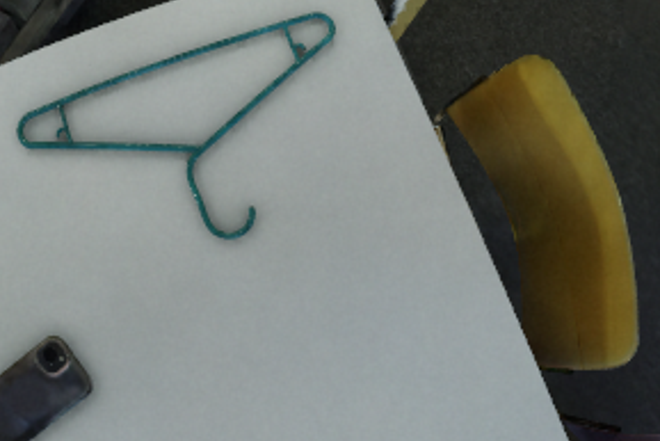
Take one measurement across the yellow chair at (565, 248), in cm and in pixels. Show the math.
Actual size ≈ 47.8 cm
Edges: (490, 75), (617, 367)
Size in the image = √((617 - 490)² + (367 - 75)²) = 318 px
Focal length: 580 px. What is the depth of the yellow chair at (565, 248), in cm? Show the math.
Depth = focal length · actual size / size in the image = 580 · 47.8 / 318 = 87.2 cm
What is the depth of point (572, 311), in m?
0.861
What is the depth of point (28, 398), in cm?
52.5
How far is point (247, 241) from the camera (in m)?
0.647
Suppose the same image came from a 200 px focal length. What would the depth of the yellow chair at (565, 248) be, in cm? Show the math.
Depth = focal length · actual size / size in the image = 200 · 47.8 / 318 = 30.1 cm
